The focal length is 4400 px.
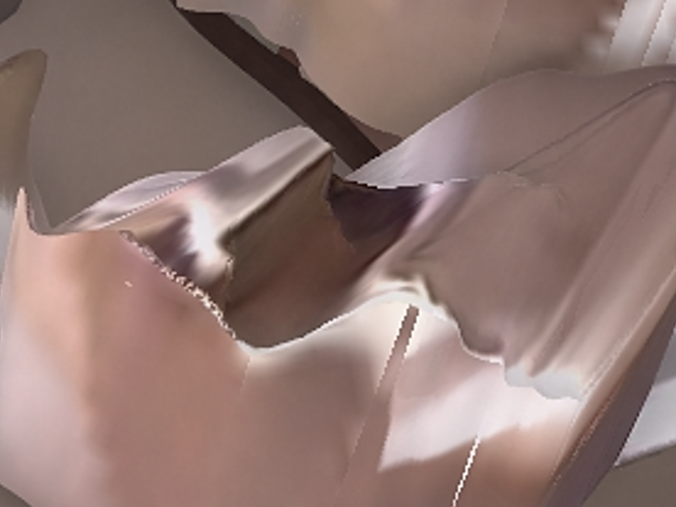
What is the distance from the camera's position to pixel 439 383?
3.921 ft

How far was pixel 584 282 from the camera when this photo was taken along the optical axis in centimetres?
120.8

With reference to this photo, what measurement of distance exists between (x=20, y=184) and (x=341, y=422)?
170 mm

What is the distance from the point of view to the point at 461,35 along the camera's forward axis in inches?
49.48

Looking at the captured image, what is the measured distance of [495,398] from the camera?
1.20 meters

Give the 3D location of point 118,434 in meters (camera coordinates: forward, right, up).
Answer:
(1.226, -0.061, -0.051)

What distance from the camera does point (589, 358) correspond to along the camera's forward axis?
1207mm

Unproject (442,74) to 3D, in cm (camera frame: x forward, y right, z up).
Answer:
(126.7, 3.0, 5.1)

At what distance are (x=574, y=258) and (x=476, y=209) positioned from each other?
3.0 centimetres

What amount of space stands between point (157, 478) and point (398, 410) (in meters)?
0.07

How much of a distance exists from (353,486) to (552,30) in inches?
5.61

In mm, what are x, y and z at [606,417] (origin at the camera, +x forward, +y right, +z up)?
(1235, 75, -46)

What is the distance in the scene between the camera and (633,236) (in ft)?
3.97

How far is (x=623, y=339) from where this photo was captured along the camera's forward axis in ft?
3.96

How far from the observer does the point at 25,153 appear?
133.2 cm

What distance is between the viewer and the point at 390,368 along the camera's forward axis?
1193mm
